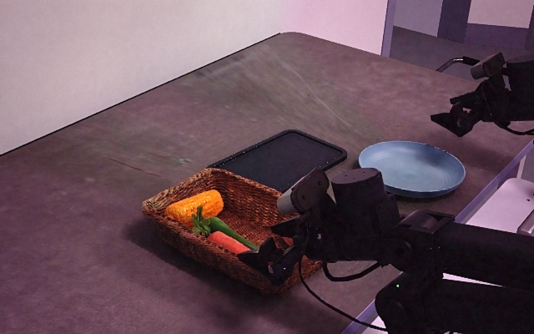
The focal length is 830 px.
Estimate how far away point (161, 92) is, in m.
1.88
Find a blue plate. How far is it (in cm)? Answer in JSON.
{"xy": [400, 165], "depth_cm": 162.4}
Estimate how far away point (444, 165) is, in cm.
162.3
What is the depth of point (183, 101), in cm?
184.5
